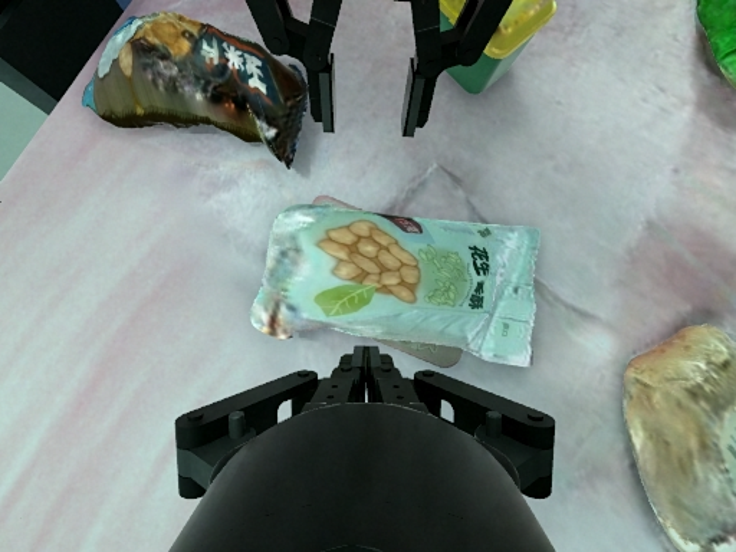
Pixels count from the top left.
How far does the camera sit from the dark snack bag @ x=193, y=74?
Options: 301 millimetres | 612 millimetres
301 millimetres
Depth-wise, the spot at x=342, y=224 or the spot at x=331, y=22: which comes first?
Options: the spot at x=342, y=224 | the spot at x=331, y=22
the spot at x=331, y=22
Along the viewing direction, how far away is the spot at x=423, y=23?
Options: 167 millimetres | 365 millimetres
167 millimetres
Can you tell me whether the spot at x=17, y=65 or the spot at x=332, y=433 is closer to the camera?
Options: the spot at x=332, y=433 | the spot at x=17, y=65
the spot at x=332, y=433
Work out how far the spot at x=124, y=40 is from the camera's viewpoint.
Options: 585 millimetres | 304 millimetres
304 millimetres
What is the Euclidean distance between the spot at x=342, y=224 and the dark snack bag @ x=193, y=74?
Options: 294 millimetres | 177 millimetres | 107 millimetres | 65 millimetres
177 millimetres
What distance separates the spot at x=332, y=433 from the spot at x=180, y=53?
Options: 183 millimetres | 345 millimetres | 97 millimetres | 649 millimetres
345 millimetres
